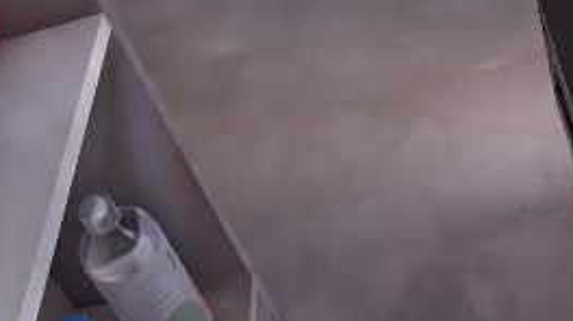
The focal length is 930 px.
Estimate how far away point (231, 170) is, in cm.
132.7
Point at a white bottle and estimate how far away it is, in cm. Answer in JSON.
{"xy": [161, 283], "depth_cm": 92.1}
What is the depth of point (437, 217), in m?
1.130
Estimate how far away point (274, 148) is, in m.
1.327
